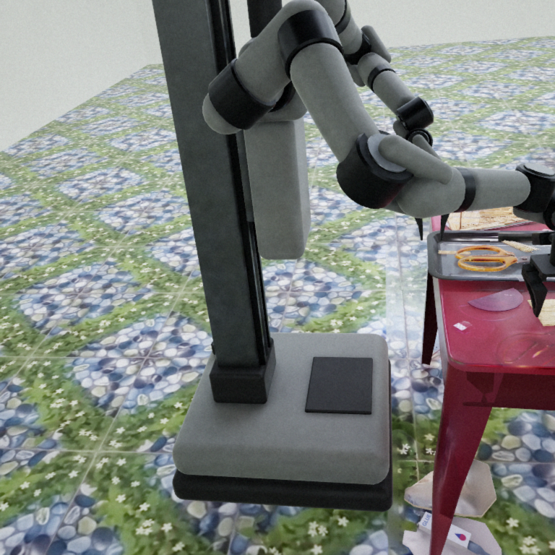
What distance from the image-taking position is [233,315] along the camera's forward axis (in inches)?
51.68

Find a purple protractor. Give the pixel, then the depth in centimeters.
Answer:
(501, 302), 109.1 centimeters

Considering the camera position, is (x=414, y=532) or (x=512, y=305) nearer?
(x=512, y=305)

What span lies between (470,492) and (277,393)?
0.479 metres

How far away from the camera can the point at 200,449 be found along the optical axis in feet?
4.254

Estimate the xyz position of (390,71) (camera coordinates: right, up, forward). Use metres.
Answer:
(0.249, 0.452, 1.322)

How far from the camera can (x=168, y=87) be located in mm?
1081

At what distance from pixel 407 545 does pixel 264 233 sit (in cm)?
71.0

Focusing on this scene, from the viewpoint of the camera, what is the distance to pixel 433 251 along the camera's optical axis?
1251mm

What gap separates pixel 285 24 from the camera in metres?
0.855

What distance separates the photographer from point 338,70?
0.813m

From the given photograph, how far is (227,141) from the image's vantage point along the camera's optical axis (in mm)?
1119

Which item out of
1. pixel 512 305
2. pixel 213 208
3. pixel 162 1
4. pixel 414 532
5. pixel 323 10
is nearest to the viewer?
pixel 323 10

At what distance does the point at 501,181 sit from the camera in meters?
0.847

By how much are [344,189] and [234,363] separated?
2.267ft

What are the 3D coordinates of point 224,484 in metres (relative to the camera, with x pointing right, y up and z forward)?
(-0.116, -0.453, 1.316)

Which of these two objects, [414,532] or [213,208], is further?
[414,532]

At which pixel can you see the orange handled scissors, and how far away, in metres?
(506, 258), 1.194 metres

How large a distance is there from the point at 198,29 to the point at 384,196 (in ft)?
1.589
